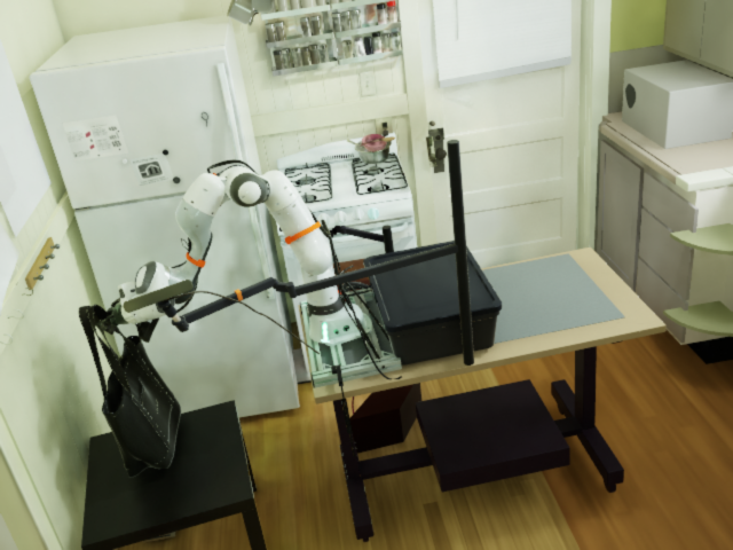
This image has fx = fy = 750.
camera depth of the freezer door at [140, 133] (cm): 281
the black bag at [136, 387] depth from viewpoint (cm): 259
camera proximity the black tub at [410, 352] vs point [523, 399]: black tub at [410, 352]
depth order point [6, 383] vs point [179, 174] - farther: point [179, 174]
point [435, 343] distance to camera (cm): 245
